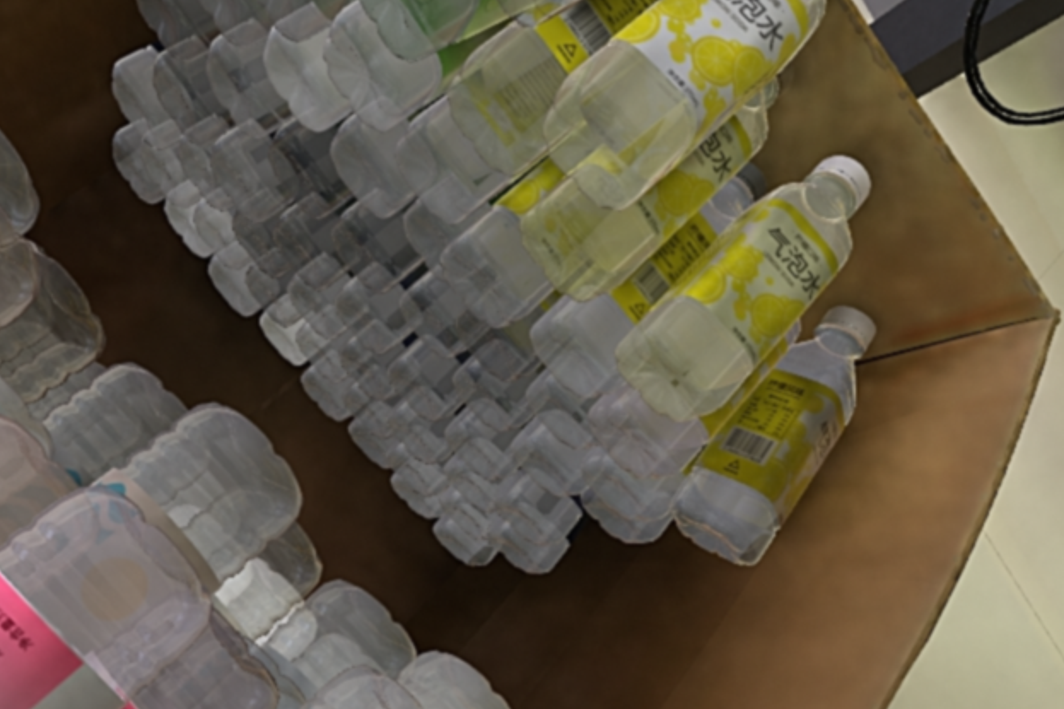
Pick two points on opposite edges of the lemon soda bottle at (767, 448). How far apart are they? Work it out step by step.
Physical size ≈ 17.1 cm
Opposite edges: (703, 548), (857, 310)
Apparent size = √((857 − 703)² + (548 − 310)²) = 283 px
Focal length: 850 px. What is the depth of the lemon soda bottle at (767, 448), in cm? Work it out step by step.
Depth = focal length × physical size ÷ apparent size = 850 × 17.1 ÷ 283 = 51.4 cm
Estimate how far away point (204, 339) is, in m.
0.715
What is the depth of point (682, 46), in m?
0.340
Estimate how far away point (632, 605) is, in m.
0.557
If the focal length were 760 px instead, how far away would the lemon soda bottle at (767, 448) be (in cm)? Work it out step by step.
Depth = focal length × physical size ÷ apparent size = 760 × 17.1 ÷ 283 = 45.9 cm
